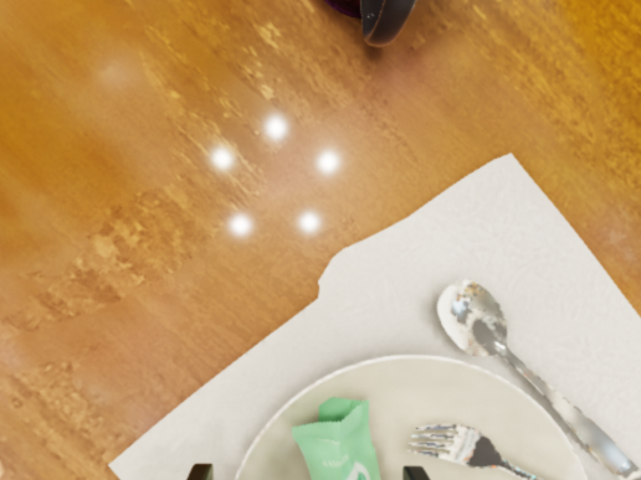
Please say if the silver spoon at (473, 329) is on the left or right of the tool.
right

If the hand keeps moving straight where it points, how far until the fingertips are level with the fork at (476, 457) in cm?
6.5

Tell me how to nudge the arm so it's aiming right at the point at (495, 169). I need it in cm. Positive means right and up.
(13.3, 14.6)

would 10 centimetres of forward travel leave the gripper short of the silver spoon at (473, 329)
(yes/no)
No.

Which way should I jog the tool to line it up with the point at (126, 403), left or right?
left

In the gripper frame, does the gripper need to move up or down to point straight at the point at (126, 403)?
down

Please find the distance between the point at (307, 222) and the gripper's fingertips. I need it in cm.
13.3

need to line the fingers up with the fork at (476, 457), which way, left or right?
right

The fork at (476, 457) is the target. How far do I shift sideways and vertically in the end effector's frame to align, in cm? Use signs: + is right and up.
(11.1, -4.3)

